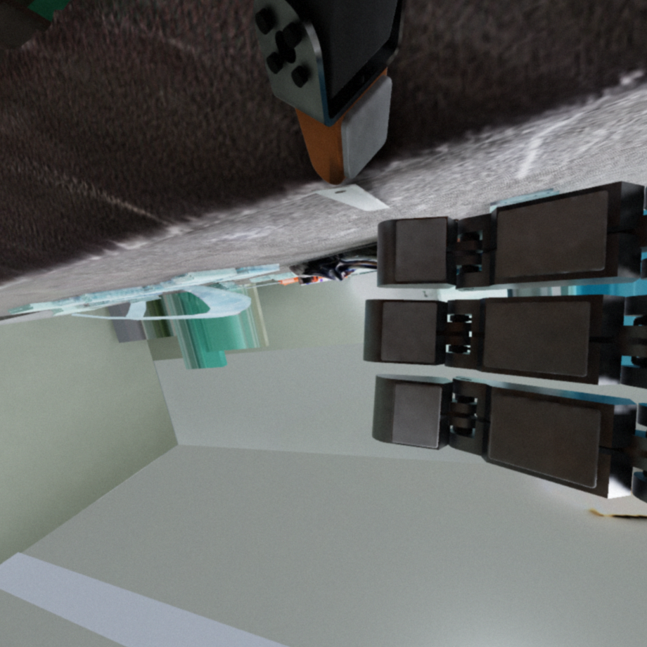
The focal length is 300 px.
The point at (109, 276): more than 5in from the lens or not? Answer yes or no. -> Yes.
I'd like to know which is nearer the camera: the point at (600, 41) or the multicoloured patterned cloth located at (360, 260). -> The point at (600, 41).
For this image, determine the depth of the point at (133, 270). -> Approx. 0.303m.
